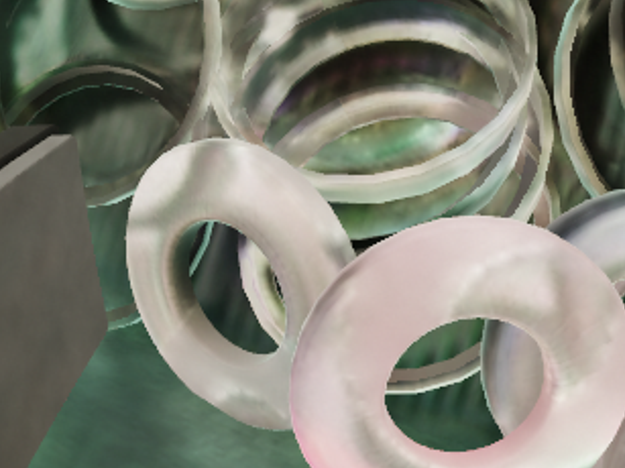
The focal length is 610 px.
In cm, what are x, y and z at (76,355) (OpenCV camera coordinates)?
(-2.8, 1.4, 6.8)

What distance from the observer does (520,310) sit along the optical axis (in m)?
0.090

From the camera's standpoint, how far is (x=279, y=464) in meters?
0.112

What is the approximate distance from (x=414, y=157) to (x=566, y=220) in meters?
0.047

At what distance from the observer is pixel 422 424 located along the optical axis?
0.129m

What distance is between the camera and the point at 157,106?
15.0 centimetres

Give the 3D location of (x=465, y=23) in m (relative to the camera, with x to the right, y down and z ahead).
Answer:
(0.032, -0.046, 0.124)

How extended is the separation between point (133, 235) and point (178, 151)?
2.5 cm

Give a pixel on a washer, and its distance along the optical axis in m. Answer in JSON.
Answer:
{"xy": [328, 410], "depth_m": 0.096}

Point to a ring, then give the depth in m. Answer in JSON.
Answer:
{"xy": [298, 35], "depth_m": 0.132}

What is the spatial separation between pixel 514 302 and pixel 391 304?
0.75 inches

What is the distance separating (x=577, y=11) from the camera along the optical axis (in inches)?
4.20

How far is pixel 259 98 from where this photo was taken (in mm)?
135

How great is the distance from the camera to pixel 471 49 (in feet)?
0.420

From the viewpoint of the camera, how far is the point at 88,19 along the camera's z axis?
15.8cm

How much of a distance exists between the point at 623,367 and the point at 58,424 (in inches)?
3.98
